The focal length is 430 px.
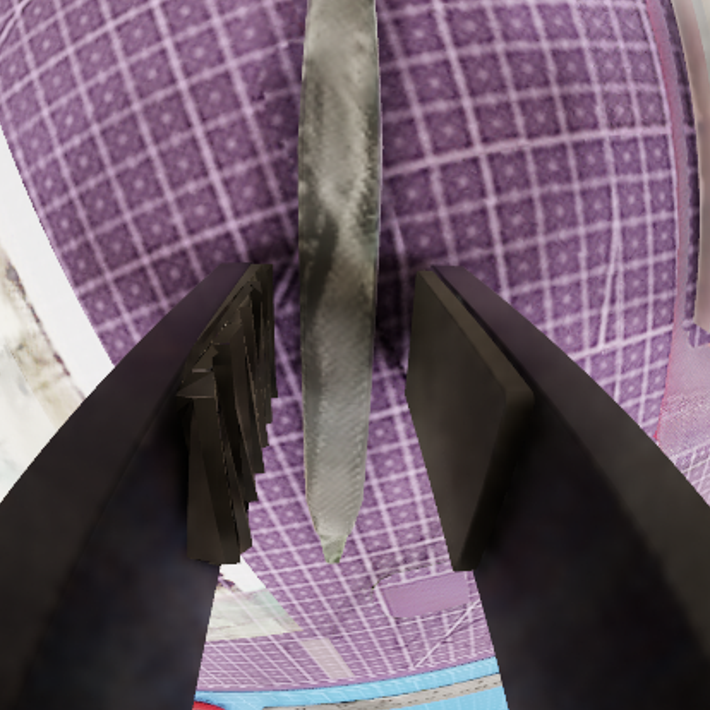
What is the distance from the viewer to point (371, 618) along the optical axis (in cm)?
13.8

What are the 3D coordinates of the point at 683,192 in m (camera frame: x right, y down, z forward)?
(0.079, -0.040, 0.077)

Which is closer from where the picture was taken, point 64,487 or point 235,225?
point 64,487

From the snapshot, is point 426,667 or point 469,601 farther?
point 426,667

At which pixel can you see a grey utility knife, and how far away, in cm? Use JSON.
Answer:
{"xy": [338, 414], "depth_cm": 8.6}

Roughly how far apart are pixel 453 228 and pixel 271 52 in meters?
0.05

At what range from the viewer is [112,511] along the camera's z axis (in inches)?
0.89

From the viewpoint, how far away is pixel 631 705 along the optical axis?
0.054 feet

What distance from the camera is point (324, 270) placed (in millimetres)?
73

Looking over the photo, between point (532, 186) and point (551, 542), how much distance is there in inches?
2.75

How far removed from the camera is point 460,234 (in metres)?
0.08

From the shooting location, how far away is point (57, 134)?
65 mm

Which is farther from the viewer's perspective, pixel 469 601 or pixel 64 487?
pixel 469 601

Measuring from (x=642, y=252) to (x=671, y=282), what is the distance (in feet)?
0.04

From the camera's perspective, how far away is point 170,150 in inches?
2.74

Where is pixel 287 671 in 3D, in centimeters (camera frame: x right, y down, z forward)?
(-3.0, 14.9, 16.0)

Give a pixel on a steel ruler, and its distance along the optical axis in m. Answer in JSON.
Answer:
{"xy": [340, 709], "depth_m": 0.186}

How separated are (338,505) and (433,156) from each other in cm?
7.9

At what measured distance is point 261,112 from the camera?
6.8 cm
